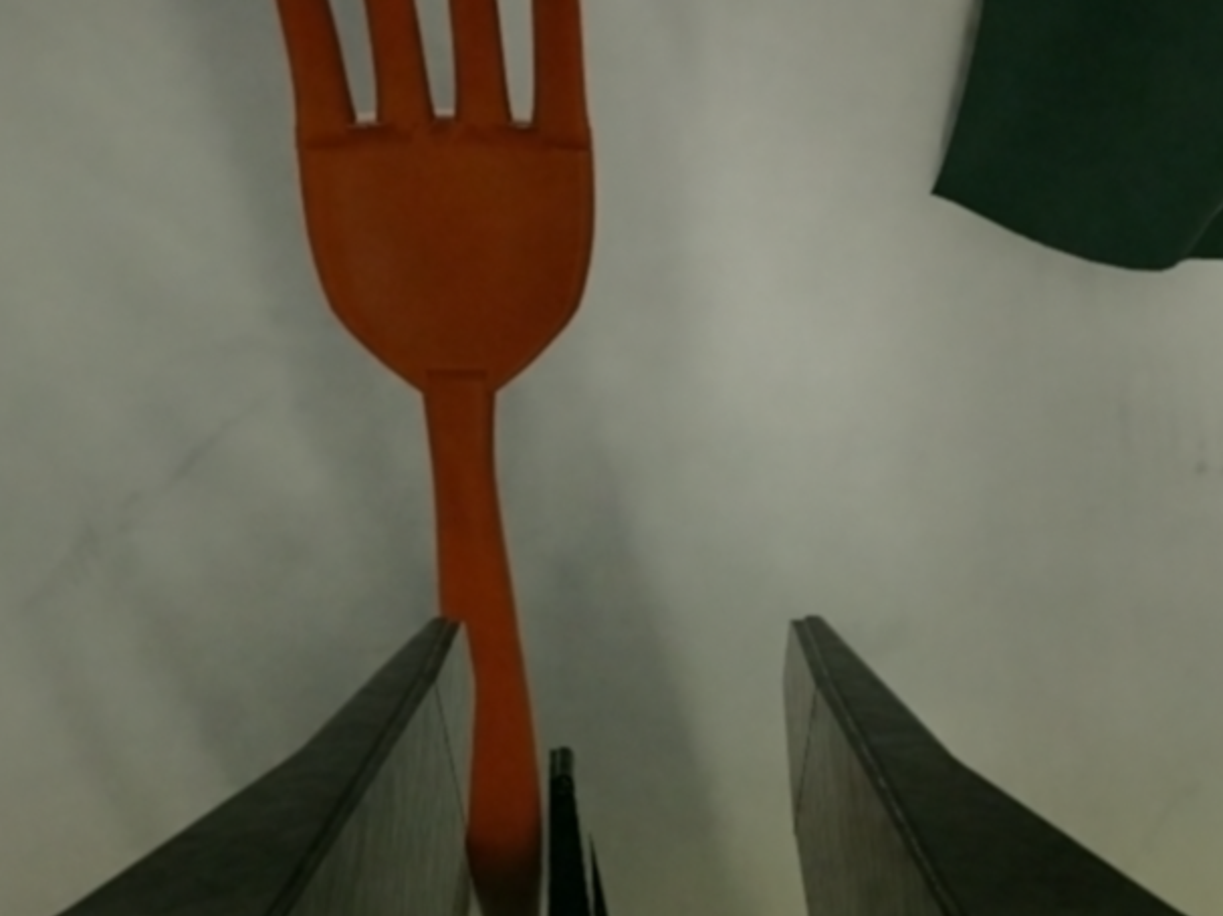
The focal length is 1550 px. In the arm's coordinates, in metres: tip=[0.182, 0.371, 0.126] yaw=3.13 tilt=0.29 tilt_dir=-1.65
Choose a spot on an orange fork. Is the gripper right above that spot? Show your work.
Orange fork: pixel (481, 204)
Spot straight below the gripper: (618, 195)
Error right in the image ≈ -0.012 m
Error up in the image ≈ 0.030 m
Image right, in the arm's axes = (cos(yaw), sin(yaw)) = (cos(3.13), sin(3.13)) = (-1.000, 0.012)
Image up, in the arm's axes = (-sin(yaw), cos(yaw)) = (-0.012, -1.000)
Move = error right * image right + error up * image up = -0.012 * (-1.000, 0.012) + 0.030 * (-0.012, -1.000) = (0.012, -0.030) m
Goal = tip + move = (0.182, 0.371) + (0.012, -0.030) = (0.194, 0.341) m
Length of the move = sqrt(0.012^2 + (-0.030)^2) = 0.032 m
Lined up (within 0.02 m)? 0.032 >= 0.02, so no
